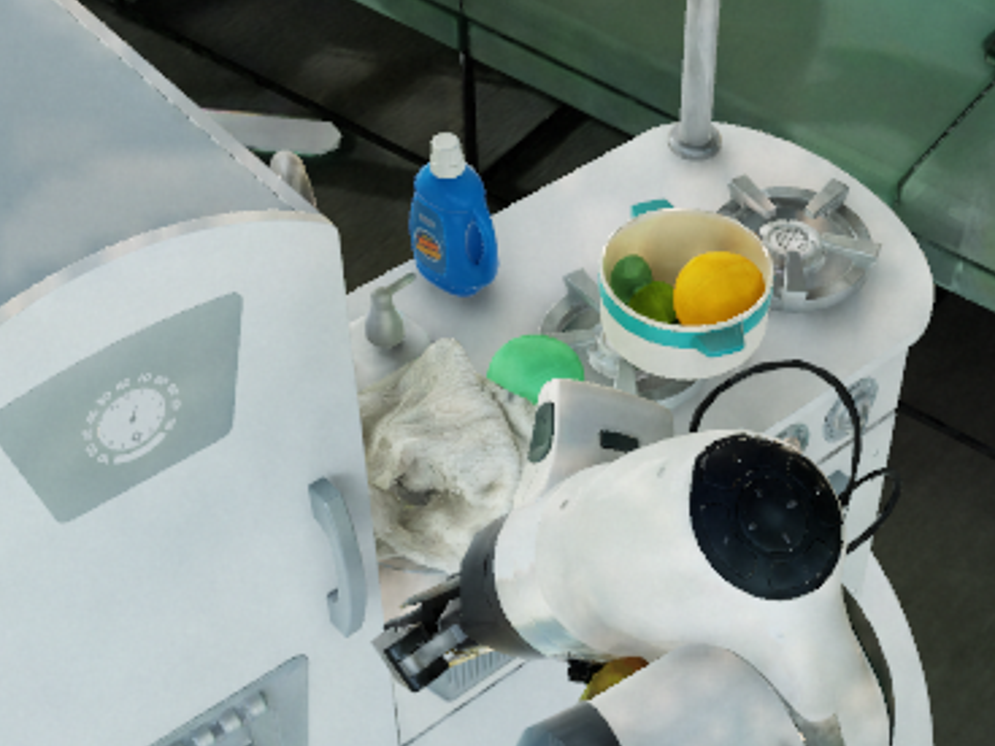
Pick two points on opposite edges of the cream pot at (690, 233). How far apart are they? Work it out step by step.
Physical size ≈ 12.8 cm
Edges: (597, 274), (767, 308)
Size in the image = sqrt((767 - 597)^2 + (308 - 274)^2) = 173 px
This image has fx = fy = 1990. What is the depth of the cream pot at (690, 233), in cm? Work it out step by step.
Distance from the camera = focal length * physical size / size in the image = 1990 * 12.8 / 173 = 147.2 cm
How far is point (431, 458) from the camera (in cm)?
135.3
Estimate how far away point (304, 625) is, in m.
1.178
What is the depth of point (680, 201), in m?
1.585
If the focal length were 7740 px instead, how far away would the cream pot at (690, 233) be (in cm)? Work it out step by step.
Distance from the camera = focal length * physical size / size in the image = 7740 * 12.8 / 173 = 572.7 cm
